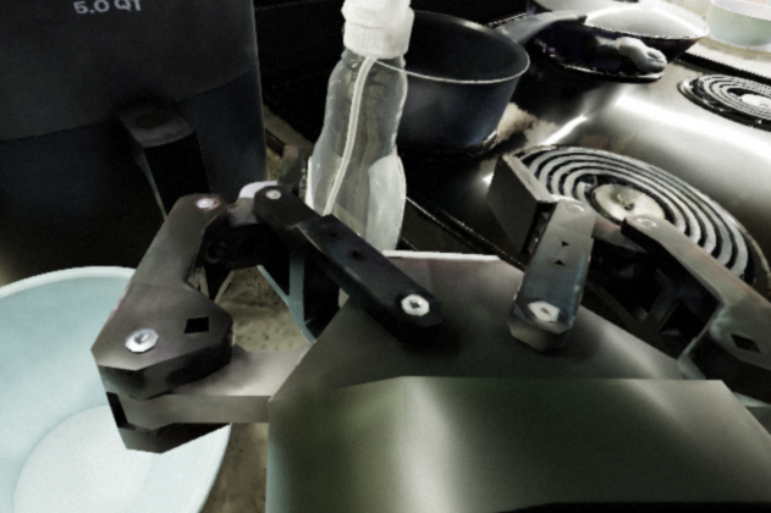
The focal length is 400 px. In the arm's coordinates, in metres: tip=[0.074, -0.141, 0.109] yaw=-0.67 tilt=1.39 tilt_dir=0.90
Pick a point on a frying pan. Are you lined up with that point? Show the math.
Frying pan: at (654, 54)
Where the gripper would land if lowered vertically: (349, 373)
Error right in the image ≈ 0.330 m
Error up in the image ≈ 0.300 m
Image right, in the arm's axes = (cos(yaw), sin(yaw)) = (cos(-0.67), sin(-0.67)) = (0.784, -0.621)
Image up, in the arm's axes = (-sin(yaw), cos(yaw)) = (0.621, 0.784)
Move = error right × image right + error up × image up = 0.330 × (0.784, -0.621) + 0.300 × (0.621, 0.784) = (0.445, 0.030) m
Target = tip + move = (0.074, -0.141) + (0.445, 0.030) = (0.519, -0.111) m
Distance to move = √(0.445² + 0.030²) = 0.446 m
Lined up (within 0.02 m)? 0.446 ≥ 0.02, so no
